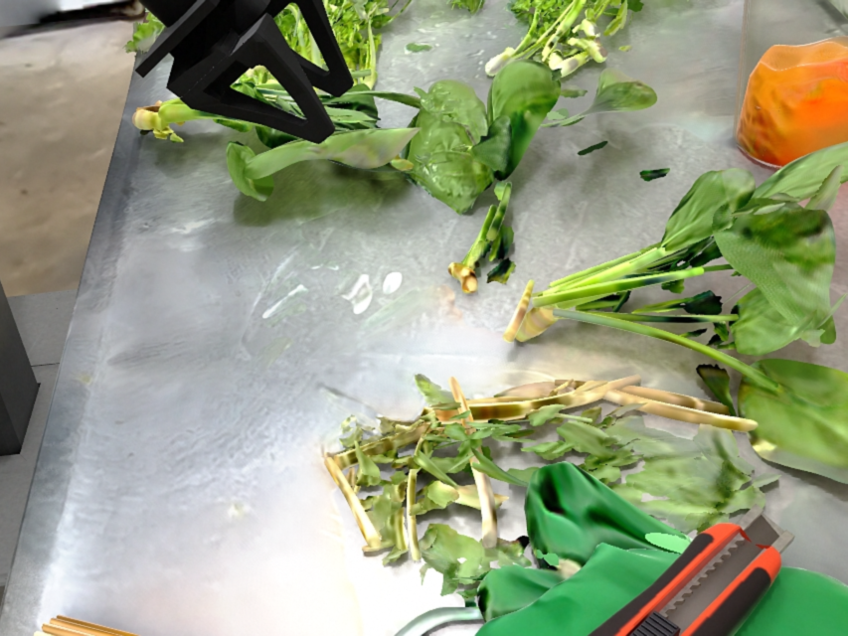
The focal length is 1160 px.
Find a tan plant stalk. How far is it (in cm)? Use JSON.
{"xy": [480, 410], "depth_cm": 59.5}
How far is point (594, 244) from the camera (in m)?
0.73
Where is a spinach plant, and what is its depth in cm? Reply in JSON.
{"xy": [765, 228], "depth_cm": 56.4}
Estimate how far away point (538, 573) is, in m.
0.51
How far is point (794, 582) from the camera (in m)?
0.48
